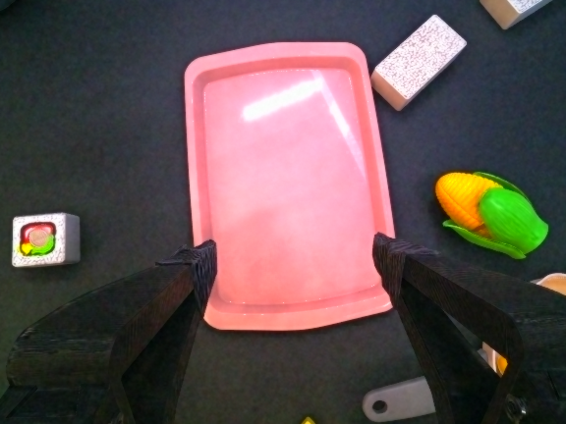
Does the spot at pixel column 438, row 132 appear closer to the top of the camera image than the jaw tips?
yes
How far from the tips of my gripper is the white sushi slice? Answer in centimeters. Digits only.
21
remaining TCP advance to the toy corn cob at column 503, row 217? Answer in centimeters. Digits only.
8
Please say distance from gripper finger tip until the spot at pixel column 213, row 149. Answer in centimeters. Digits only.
17
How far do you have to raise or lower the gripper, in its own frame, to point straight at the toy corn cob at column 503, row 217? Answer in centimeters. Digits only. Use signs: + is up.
-4
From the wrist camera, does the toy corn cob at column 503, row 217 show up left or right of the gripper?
right
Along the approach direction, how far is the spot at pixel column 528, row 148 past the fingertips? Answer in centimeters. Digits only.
15
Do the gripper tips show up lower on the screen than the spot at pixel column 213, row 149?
yes
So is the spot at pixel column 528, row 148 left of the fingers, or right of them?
right
